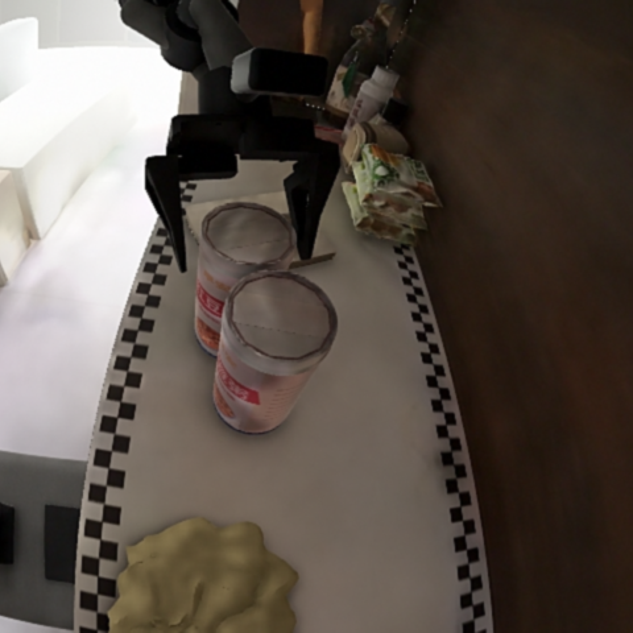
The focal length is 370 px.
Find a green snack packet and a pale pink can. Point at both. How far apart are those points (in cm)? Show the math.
Green snack packet: pixel (391, 165), depth ≈ 41.1 cm
Pale pink can: pixel (235, 387), depth ≈ 21.8 cm
Offset across the image ≈ 26.8 cm
Depth offset = 41.1 - 21.8 = 19.3 cm
Straight-line distance = √(offset across the image² + depth offset²) = √(26.8² + 19.3²) = 33.0 cm
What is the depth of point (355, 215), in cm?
45.4
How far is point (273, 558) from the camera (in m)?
0.219
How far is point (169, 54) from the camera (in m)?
0.222
